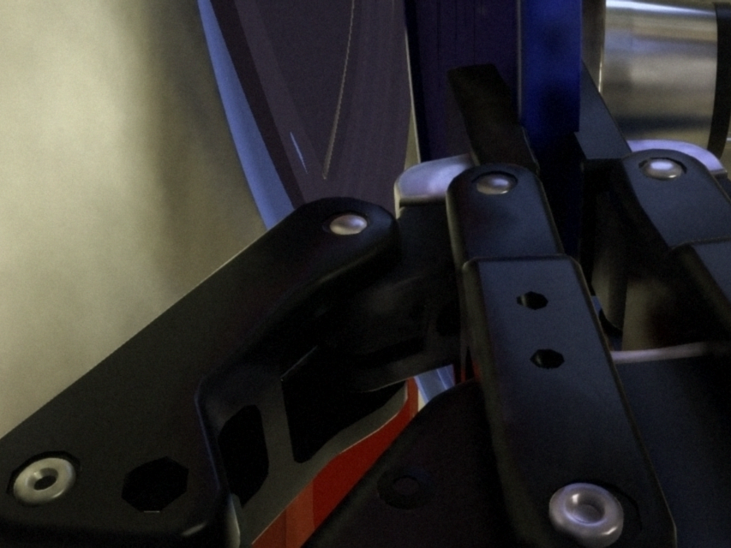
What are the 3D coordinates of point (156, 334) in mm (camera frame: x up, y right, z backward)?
(-6, -21, -106)

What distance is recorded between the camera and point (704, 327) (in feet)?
0.335

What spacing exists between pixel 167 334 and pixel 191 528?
2.6 centimetres

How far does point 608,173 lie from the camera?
0.444ft

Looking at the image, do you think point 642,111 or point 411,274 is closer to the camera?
point 411,274

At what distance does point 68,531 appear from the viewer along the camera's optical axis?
0.085 metres

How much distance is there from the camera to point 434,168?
14.3 cm

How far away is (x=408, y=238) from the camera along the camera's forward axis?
0.419 ft

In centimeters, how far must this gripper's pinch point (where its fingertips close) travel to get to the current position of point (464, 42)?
4.5

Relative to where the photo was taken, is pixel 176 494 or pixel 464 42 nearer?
pixel 176 494

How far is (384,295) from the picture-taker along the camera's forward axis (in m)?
0.121

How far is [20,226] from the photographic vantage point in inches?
6.18

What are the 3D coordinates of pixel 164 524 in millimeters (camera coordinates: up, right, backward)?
(-20, -16, -85)

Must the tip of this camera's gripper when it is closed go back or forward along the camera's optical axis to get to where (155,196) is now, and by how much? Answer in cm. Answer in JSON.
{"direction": "forward", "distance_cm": 3.6}

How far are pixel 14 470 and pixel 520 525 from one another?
4.4 cm

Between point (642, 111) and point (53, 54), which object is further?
point (642, 111)

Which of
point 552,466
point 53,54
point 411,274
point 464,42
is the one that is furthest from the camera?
point 464,42

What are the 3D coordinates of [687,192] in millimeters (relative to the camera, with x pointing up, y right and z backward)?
(10, 38, -122)

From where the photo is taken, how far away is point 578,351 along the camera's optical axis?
94 mm

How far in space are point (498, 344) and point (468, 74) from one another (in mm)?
77

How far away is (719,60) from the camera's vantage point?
0.592m

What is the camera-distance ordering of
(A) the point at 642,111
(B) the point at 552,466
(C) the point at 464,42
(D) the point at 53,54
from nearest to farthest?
(B) the point at 552,466, (D) the point at 53,54, (C) the point at 464,42, (A) the point at 642,111

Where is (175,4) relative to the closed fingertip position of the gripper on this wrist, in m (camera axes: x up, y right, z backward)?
(0.030, -0.063, -0.042)

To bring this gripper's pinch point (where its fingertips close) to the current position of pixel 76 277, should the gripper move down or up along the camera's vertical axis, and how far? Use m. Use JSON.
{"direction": "down", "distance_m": 0.026}

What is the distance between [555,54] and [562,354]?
0.190 ft

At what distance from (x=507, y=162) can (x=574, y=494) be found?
2.63 inches
